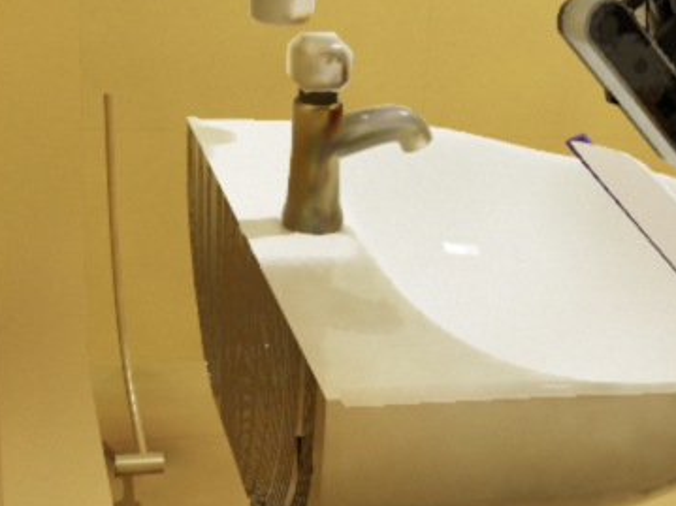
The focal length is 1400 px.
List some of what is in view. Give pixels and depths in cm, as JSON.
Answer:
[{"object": "basin tap", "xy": [326, 121], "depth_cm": 89.8}]

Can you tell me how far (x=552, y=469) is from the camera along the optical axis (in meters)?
0.760

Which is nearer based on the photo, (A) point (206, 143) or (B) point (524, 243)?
(A) point (206, 143)

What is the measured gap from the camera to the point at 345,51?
0.886 metres

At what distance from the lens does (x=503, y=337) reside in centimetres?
108.5

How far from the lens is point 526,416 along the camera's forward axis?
0.740m

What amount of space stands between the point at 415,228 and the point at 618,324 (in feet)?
0.613

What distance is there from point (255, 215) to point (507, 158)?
12.63 inches

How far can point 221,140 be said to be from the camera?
109.7cm

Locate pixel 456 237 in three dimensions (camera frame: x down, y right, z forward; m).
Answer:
(-0.013, 0.098, 1.156)

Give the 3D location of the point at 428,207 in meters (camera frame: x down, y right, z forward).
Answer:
(-0.038, 0.075, 1.162)

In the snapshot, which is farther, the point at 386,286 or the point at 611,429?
the point at 386,286

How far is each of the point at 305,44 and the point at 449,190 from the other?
1.062 ft

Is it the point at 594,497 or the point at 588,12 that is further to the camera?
the point at 594,497

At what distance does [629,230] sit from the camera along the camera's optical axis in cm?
112.4

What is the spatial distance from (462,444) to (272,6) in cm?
44.1

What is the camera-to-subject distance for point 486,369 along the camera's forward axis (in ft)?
2.469

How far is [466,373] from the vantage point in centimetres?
74.6
